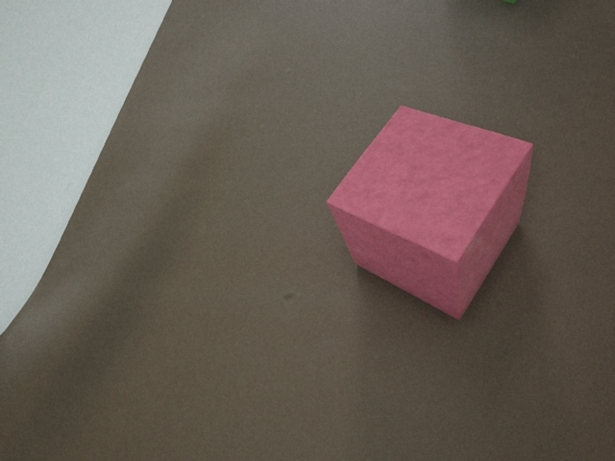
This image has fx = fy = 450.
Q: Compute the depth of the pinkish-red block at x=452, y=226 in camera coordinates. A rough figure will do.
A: 17 cm.
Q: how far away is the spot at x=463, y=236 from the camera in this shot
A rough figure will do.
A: 17 cm.
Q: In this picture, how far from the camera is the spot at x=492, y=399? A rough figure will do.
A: 19 cm.
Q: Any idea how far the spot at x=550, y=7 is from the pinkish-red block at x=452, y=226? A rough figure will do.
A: 22 cm.
